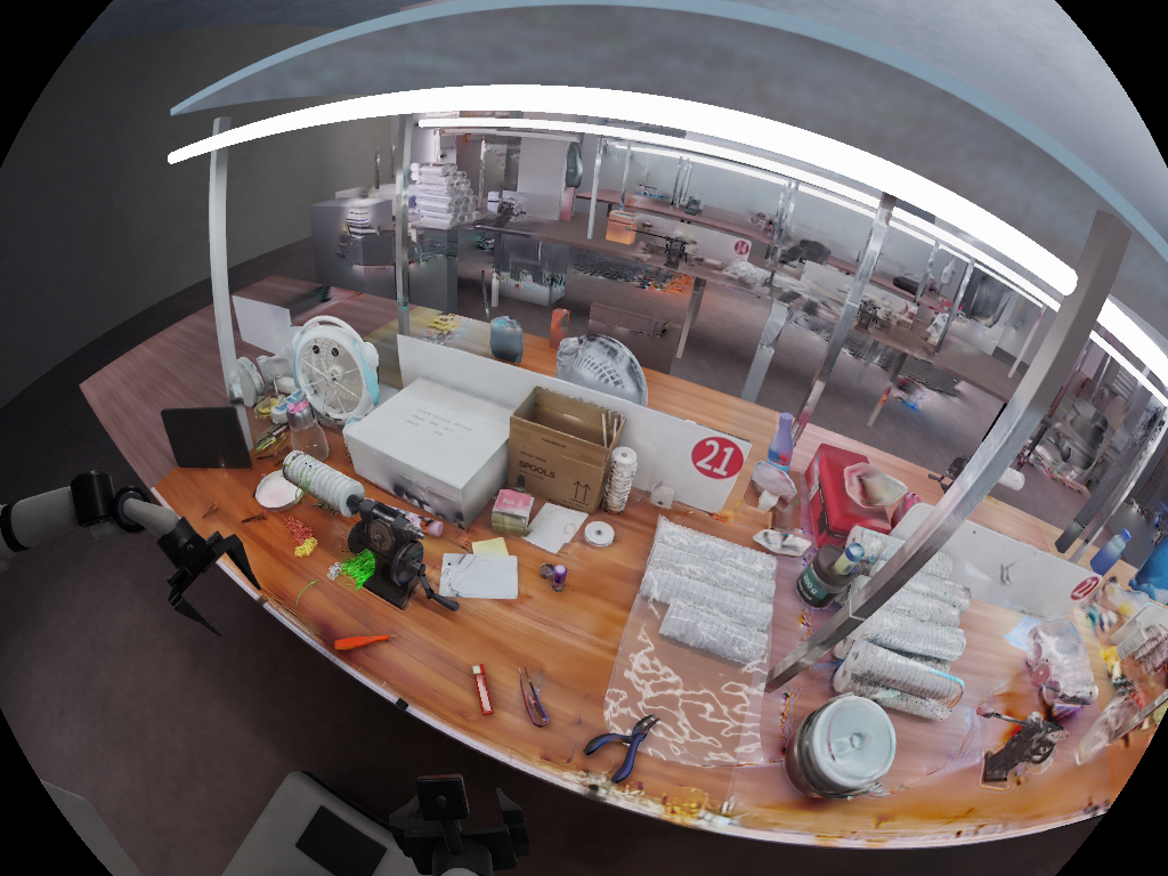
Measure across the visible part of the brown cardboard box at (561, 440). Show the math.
Real size ~ 21.1 cm
Opposite edges: (542, 498), (575, 398)
Size in the image = sqrt((575 - 542)**2 + (498 - 398)**2) = 105 px
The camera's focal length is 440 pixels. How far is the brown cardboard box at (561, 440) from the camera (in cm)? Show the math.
Depth = focal length * real size / size in the image = 440 * 21.1 / 105 = 88.4 cm
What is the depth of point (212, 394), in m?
1.01
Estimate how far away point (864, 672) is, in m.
0.54
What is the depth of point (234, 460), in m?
0.80
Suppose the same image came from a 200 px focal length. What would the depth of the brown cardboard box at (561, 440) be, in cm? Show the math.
Depth = focal length * real size / size in the image = 200 * 21.1 / 105 = 40.2 cm
